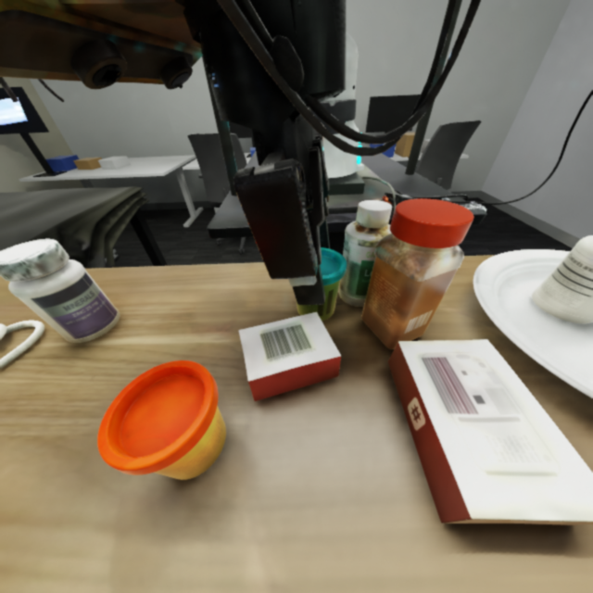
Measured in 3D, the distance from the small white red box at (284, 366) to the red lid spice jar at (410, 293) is 10 centimetres.
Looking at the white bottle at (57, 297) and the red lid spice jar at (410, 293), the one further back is the white bottle.
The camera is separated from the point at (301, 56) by 9 centimetres.
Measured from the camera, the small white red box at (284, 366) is 15 centimetres away.
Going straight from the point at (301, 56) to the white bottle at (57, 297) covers 23 centimetres.
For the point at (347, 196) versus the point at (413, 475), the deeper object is the point at (347, 196).
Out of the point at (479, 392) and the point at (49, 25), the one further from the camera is the point at (479, 392).
